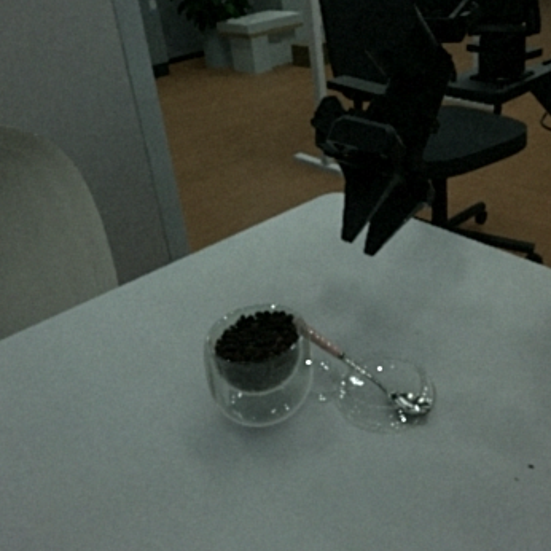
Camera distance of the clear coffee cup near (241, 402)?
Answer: 533 millimetres
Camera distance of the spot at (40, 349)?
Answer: 718 millimetres
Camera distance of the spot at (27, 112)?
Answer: 1567 millimetres
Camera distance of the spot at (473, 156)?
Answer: 1738 millimetres
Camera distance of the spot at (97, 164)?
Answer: 1730 millimetres
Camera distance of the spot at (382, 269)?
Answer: 763 millimetres
